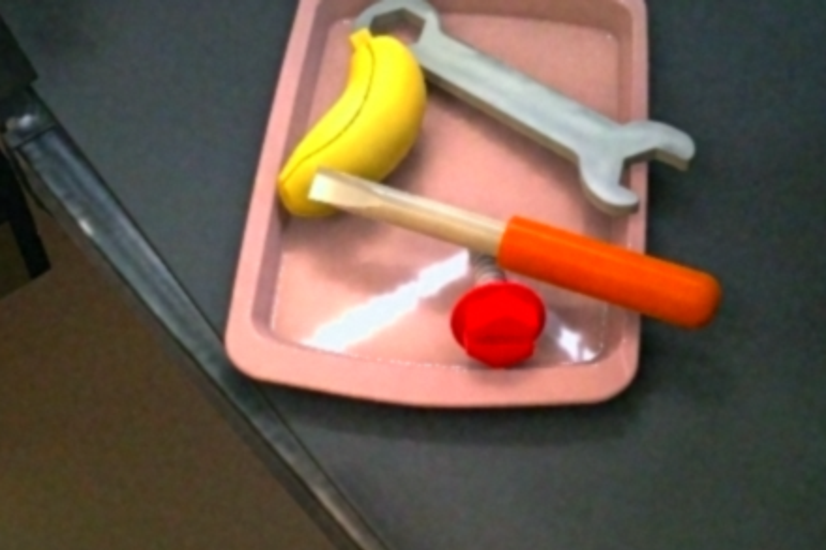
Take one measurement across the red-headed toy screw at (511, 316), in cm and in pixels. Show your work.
Real size ≈ 3.3 cm
Edges: (458, 303), (544, 325)
Size in pixels = √((544 − 458)² + (325 − 303)²) = 89 px
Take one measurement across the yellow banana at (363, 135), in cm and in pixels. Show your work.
Real size ≈ 3.5 cm
Edges: (324, 116), (403, 156)
Size in pixels = √((403 − 324)² + (156 − 116)²) = 89 px
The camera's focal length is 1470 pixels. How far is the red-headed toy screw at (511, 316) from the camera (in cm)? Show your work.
Distance = focal length × real size ÷ size in pixels = 1470 × 3.3 ÷ 89 = 54.5 cm
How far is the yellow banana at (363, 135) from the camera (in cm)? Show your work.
Distance = focal length × real size ÷ size in pixels = 1470 × 3.5 ÷ 89 = 57.8 cm
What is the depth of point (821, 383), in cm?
52.6
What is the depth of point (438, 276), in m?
0.560
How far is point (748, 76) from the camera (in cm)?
61.7
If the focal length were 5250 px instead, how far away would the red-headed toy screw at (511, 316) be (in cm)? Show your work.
Distance = focal length × real size ÷ size in pixels = 5250 × 3.3 ÷ 89 = 194.7 cm
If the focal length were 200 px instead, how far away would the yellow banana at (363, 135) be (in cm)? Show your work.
Distance = focal length × real size ÷ size in pixels = 200 × 3.5 ÷ 89 = 7.9 cm
